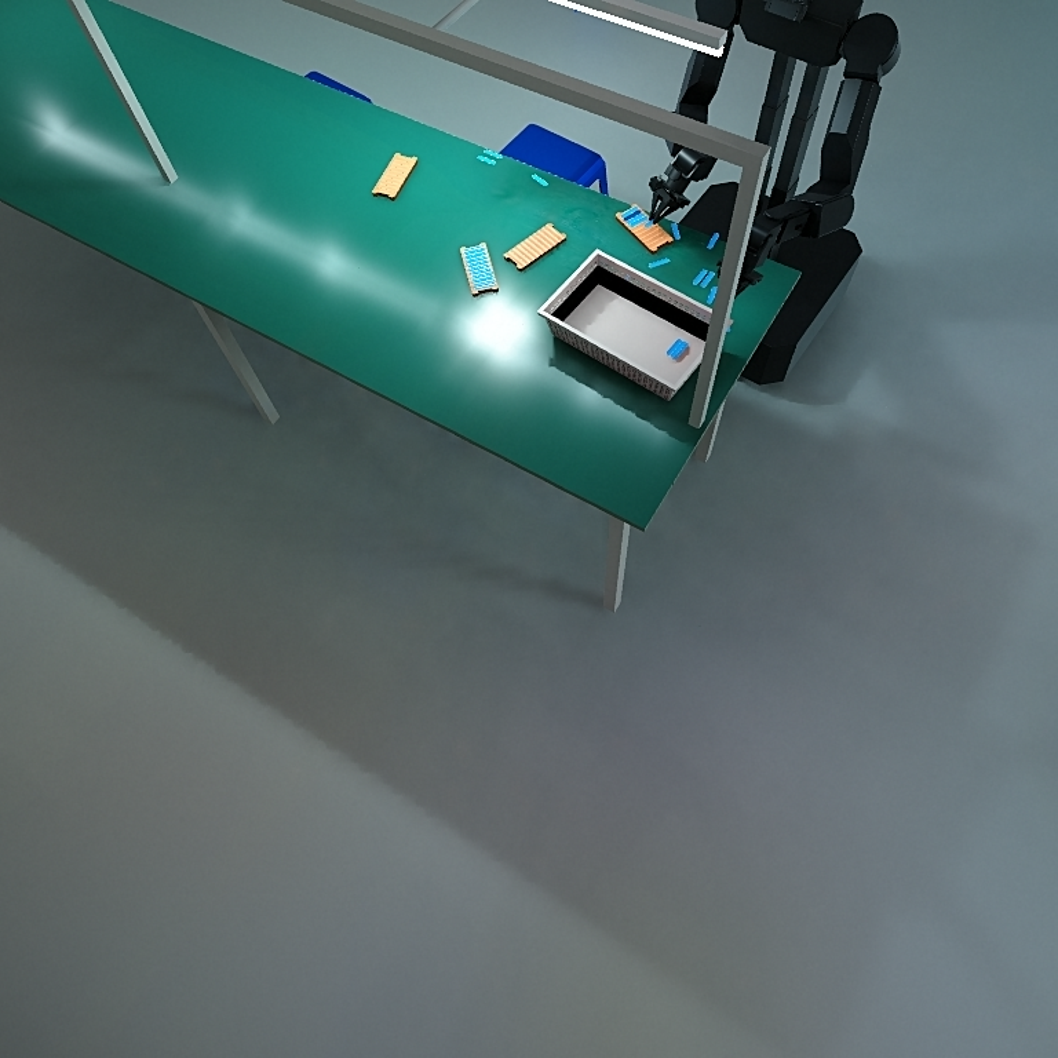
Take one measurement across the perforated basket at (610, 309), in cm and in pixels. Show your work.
Real span ≈ 25.7 cm
Opposite edges: (603, 363), (652, 278)
Apparent span = sqrt((652 - 603)^2 + (363 - 278)^2) = 98 px
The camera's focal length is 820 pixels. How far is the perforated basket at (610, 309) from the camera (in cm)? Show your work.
Depth = focal length * real span / apparent span = 820 * 25.7 / 98 = 215.0 cm
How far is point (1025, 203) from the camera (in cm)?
325.2
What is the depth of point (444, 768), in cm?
240.2
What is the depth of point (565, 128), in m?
3.587
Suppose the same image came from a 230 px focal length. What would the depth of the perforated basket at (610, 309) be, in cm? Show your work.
Depth = focal length * real span / apparent span = 230 * 25.7 / 98 = 60.3 cm
